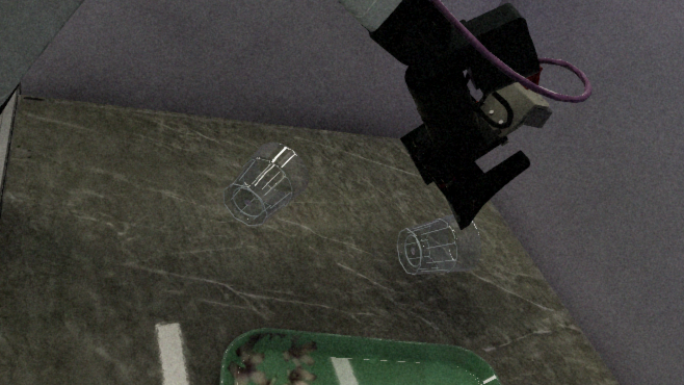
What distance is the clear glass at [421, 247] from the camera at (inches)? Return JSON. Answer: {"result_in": 28.6}
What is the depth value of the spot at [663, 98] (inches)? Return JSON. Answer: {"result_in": 26.9}
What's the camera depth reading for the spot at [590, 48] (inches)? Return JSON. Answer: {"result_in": 31.4}
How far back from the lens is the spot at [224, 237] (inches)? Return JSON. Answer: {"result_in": 28.3}
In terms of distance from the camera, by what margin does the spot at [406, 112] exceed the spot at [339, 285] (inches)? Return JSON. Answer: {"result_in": 15.2}
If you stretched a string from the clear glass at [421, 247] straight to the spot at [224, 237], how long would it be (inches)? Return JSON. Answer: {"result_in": 9.7}
